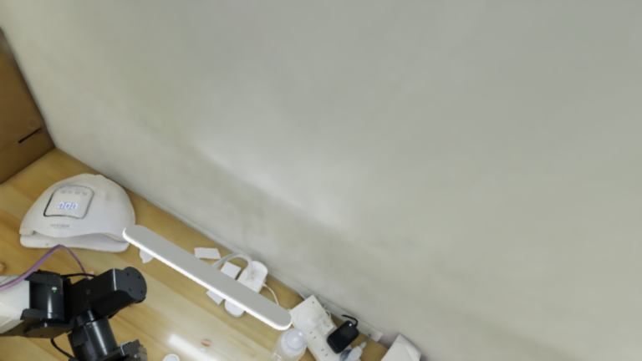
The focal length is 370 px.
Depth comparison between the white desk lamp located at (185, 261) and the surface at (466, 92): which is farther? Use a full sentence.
Of the white desk lamp located at (185, 261) and the surface at (466, 92), the one farther from the camera is the white desk lamp located at (185, 261).
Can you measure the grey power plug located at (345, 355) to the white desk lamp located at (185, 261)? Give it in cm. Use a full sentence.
Taking depth into account, the grey power plug located at (345, 355) and the white desk lamp located at (185, 261) are 42.3 cm apart.
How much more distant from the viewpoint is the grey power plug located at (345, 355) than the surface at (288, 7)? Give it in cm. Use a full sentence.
The depth of the grey power plug located at (345, 355) exceeds that of the surface at (288, 7) by 38.6 cm.
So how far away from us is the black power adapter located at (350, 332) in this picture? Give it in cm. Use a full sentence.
As far as I can tell, the black power adapter located at (350, 332) is 77.2 cm from the camera.
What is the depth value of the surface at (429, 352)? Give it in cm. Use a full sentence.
The surface at (429, 352) appears at a camera distance of 77.8 cm.
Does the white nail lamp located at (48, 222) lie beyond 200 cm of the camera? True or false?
false
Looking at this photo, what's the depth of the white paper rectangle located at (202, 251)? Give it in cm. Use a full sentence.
The estimated depth of the white paper rectangle located at (202, 251) from the camera is 86.1 cm.
